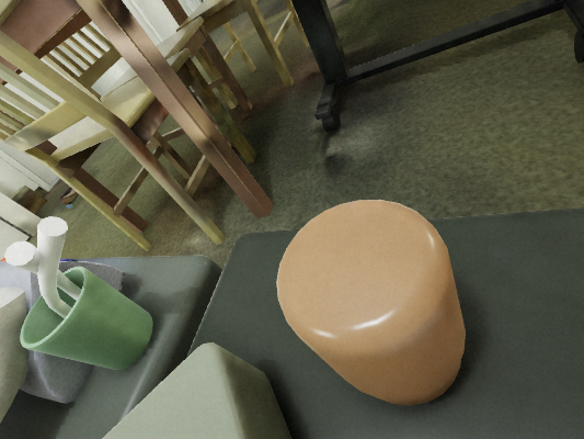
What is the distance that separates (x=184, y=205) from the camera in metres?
0.89

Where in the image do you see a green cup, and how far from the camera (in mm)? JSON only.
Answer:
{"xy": [98, 306], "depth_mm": 198}

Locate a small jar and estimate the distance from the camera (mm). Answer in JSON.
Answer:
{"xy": [373, 259], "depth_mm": 99}

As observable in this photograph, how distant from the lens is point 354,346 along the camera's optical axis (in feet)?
0.29

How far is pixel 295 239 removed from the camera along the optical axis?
0.403 ft

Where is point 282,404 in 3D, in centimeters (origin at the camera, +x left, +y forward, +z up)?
(0.6, 16.3, -9.7)

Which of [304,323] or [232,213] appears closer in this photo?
[304,323]

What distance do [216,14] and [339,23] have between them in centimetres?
75.4

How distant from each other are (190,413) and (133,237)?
3.754 ft

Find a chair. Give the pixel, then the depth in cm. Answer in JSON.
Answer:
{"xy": [141, 122], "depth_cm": 79.2}

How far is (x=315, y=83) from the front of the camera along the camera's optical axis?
1.42m

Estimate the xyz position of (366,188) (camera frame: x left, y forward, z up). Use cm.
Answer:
(-20.1, 86.9, 8.5)

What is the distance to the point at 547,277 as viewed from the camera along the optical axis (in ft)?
0.49

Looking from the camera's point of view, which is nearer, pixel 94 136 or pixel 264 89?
pixel 94 136

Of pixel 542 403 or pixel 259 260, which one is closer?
pixel 542 403

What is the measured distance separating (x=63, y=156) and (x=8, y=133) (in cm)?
14.3

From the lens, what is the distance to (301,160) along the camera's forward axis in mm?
1090

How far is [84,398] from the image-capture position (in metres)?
0.23

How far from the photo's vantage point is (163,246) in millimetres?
1150

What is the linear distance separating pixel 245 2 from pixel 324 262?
1.49 m

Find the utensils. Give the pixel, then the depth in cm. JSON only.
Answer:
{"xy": [50, 229], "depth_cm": 15.8}
